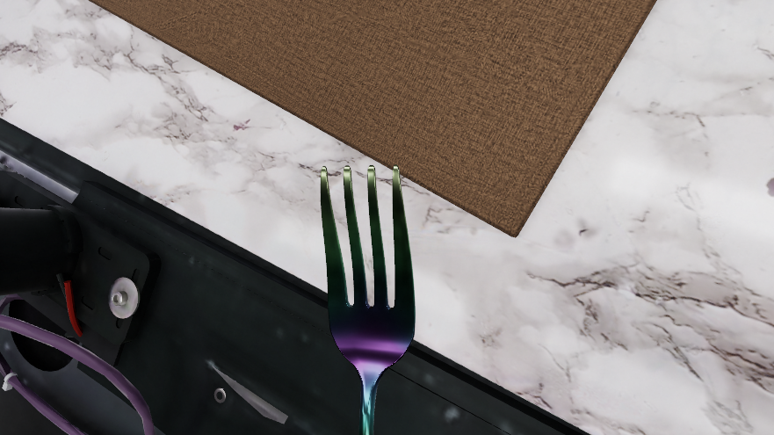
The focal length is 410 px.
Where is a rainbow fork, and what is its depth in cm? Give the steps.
Location: (365, 323)
Opposite edges: (339, 349), (410, 345)
Size in pixels = sqrt((410 - 339)**2 + (349 - 345)**2) = 71 px
True size ~ 2.1 cm
Depth = focal length * true size / size in pixels = 410 * 2.1 / 71 = 12.1 cm
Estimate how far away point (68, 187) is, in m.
0.348
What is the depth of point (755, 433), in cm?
17.9
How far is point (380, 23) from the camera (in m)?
0.252
